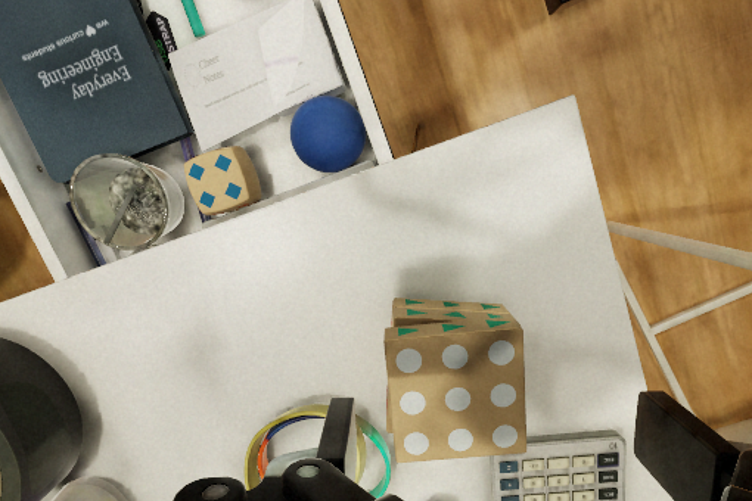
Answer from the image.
Would you mind estimating how wide the puzzle cube near (446, 372) is in cm? Digits only.
5.6
Report the depth value at the dark blue book. [cm] Digits only.
43.6
In this picture, how far from the camera is the white box near (283, 41) in cm? Digits only.
42.3
Does the clear round container near (86, 190) or the puzzle cube near (446, 372) sit farther from the camera?
clear round container
